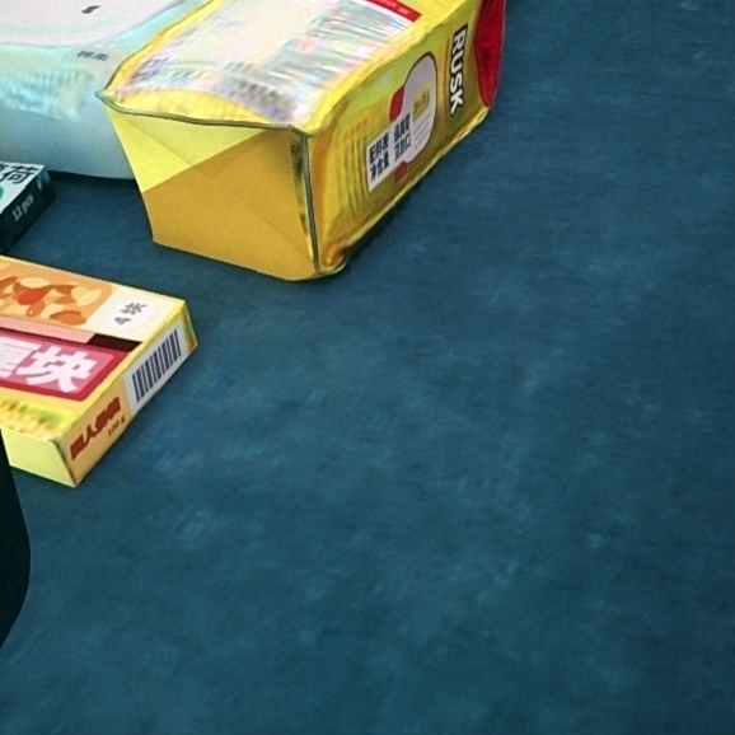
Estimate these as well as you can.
To be level with the yellow snack bag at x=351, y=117, the gripper must still advance 0.29 metres.
The TCP must translate sideways to align with the yellow snack bag, by 0.02 metres left.
For the fingertips to be even with the point at x=492, y=33, the arm must advance 0.41 metres.
The left/right gap between the gripper fingers and the point at x=492, y=33 measures 0.04 metres right.
The distance separating the point at x=163, y=366 from the fingertips is 0.26 metres.
